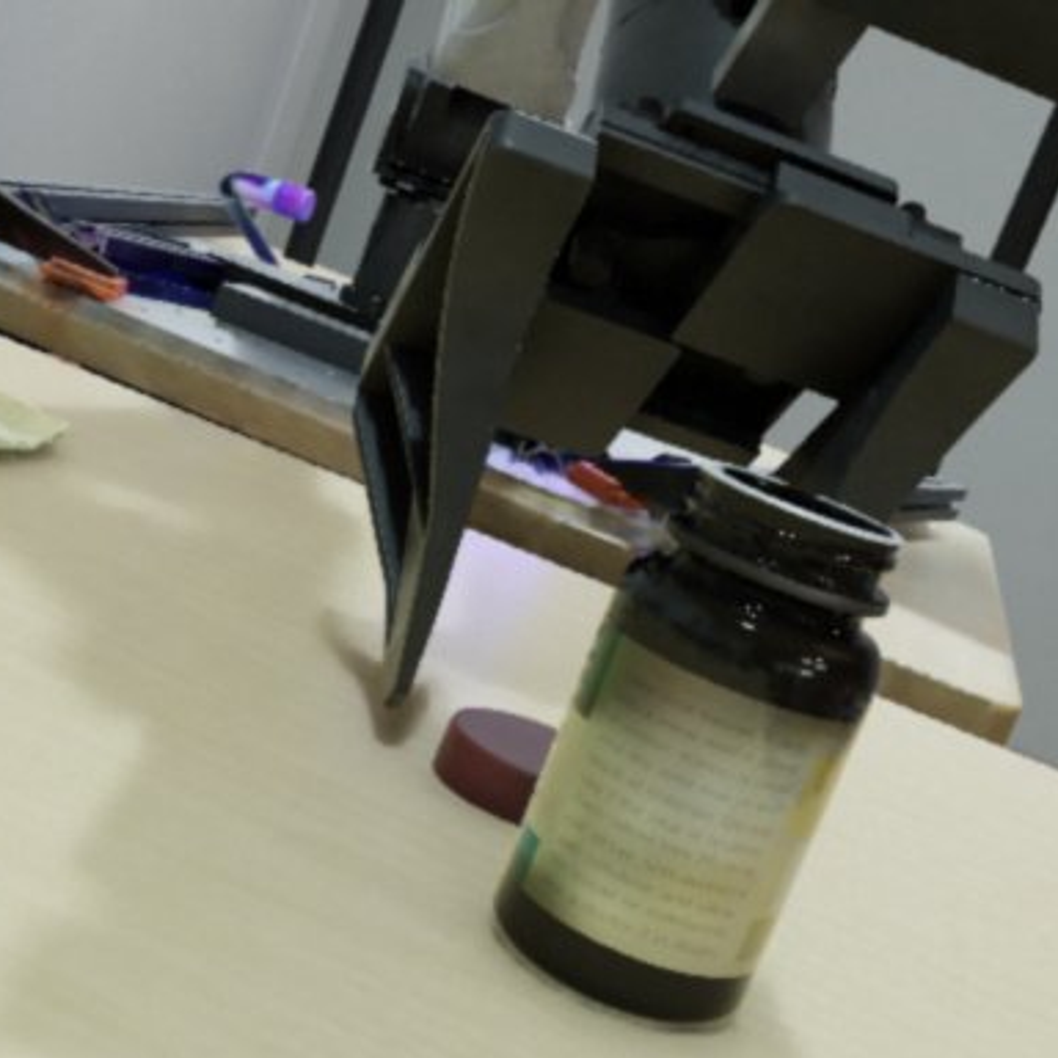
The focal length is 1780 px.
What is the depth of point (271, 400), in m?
0.767
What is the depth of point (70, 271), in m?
0.778
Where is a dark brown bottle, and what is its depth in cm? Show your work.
Pixel: (637, 833)
Edge pixels: (594, 1002), (807, 493)
Size in pixels = sqrt((807 - 594)**2 + (1002 - 493)**2) = 552 px
Real size ~ 8.9 cm
Distance = focal length * real size / size in pixels = 1780 * 8.9 / 552 = 28.7 cm
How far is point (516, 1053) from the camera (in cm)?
26.7
